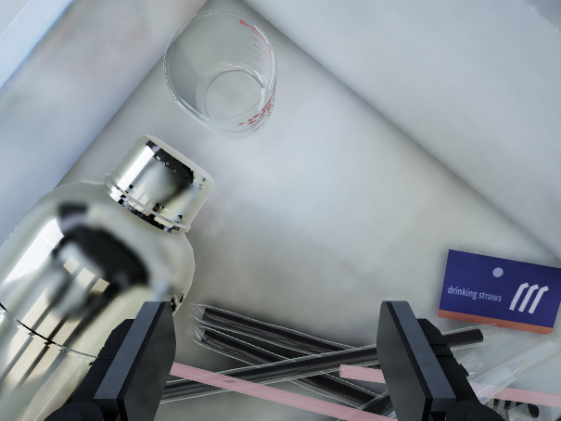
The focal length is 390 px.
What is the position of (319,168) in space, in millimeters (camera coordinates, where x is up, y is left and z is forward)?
(22, -20, 204)

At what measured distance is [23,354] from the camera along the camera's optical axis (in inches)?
5.25

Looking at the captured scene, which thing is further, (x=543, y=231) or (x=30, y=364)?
(x=543, y=231)

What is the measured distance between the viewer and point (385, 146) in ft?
0.669

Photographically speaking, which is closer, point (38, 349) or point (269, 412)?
point (38, 349)

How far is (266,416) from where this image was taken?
0.206 metres

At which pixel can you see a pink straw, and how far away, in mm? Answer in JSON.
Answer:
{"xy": [236, 384], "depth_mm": 187}

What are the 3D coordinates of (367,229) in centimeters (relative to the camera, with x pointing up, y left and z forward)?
(-1.0, -4.6, 20.5)

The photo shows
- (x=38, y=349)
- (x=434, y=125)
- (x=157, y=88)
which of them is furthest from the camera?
(x=157, y=88)

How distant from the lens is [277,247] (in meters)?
0.205

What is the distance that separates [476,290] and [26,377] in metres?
0.200

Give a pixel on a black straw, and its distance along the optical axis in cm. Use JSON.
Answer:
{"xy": [361, 357], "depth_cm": 19.2}

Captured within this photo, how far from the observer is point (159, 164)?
149 millimetres

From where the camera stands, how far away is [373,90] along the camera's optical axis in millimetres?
186

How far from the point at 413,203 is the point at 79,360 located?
6.51 inches

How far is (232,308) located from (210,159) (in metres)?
0.079

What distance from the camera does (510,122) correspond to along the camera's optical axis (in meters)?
0.132

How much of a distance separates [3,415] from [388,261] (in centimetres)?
17.3

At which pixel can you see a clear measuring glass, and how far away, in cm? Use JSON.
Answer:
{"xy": [208, 46], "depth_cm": 17.3}

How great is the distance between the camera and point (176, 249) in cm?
15.7
